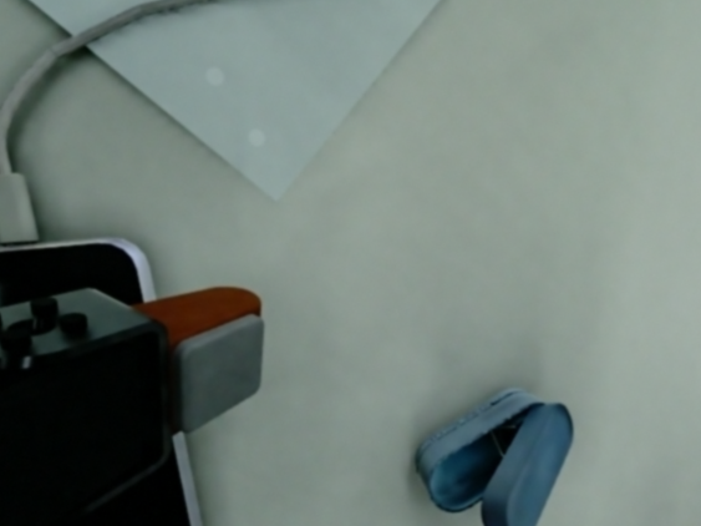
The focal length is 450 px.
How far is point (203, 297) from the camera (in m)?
0.110
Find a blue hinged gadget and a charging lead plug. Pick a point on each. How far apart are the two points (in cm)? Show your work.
Blue hinged gadget: pixel (473, 468), depth ~ 20.6 cm
Charging lead plug: pixel (11, 215), depth ~ 14.3 cm
Offset in the image plane ~ 18.6 cm
Depth offset = 20.6 - 14.3 = 6.3 cm
Distance = sqrt(offset in the image plane**2 + depth offset**2) = sqrt(18.6**2 + 6.3**2) = 19.6 cm
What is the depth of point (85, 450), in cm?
8.1
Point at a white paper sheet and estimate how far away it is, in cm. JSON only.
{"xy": [280, 109], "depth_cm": 16.9}
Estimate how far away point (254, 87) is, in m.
0.165
